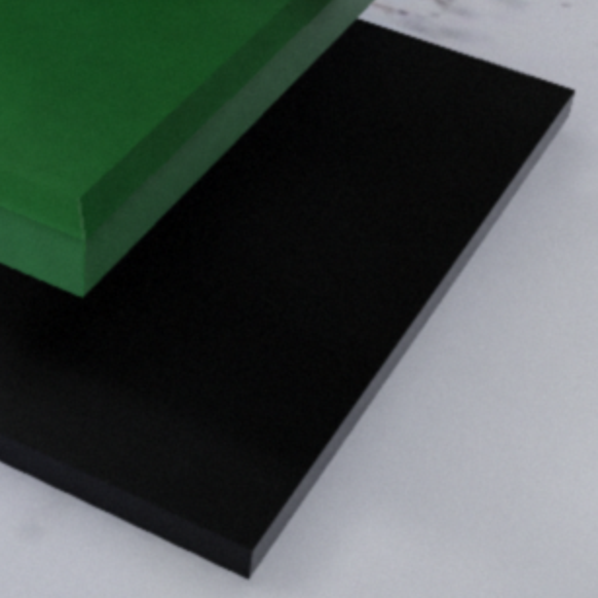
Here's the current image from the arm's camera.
* **distance to pixel (384,273) minus distance to pixel (267,540) (m):** 0.05
* **pixel (6,411) camera range (m):** 0.27
* **pixel (573,96) distance from viewpoint (m):** 0.36
